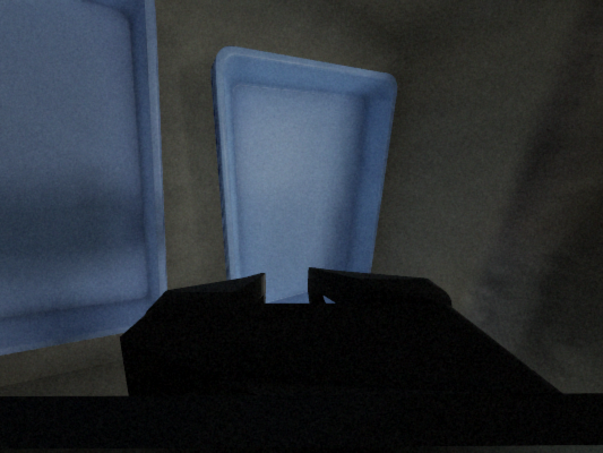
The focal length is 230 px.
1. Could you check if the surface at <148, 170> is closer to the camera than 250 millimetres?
yes
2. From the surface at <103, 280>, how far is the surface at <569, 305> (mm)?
402
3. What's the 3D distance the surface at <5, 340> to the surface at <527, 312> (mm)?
443
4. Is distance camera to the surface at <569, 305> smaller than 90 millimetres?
no
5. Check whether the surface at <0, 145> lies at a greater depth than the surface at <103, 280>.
no
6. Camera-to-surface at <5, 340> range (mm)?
164
